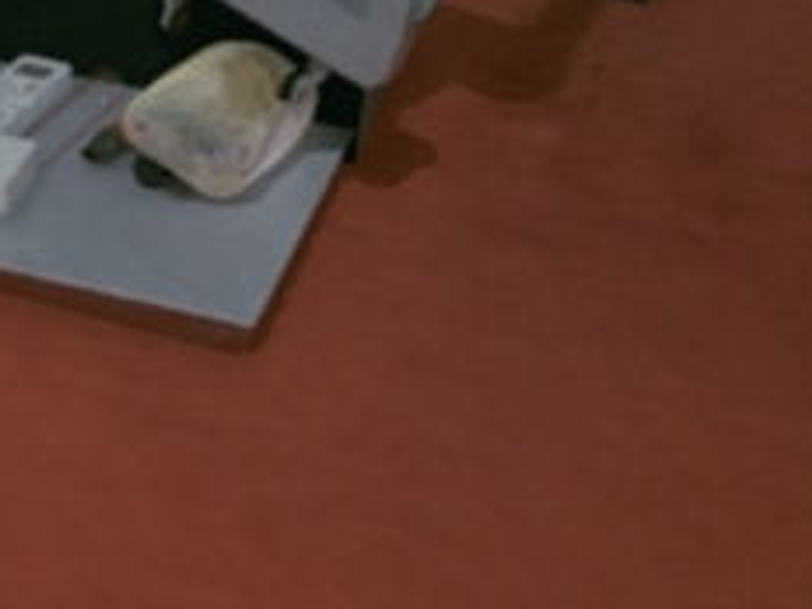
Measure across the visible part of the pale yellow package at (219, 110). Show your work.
True size ≈ 9.1 cm
Edges: (175, 66), (272, 164)
Size in pixels = √((272 − 175)² + (164 − 66)²) = 138 px
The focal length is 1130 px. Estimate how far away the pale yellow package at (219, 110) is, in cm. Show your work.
Distance from the camera = focal length × true size / size in pixels = 1130 × 9.1 / 138 = 74.5 cm
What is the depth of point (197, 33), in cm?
84.0
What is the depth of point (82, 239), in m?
0.719
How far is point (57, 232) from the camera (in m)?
0.724
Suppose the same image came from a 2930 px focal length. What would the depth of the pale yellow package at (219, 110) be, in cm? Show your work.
Distance from the camera = focal length × true size / size in pixels = 2930 × 9.1 / 138 = 193.2 cm
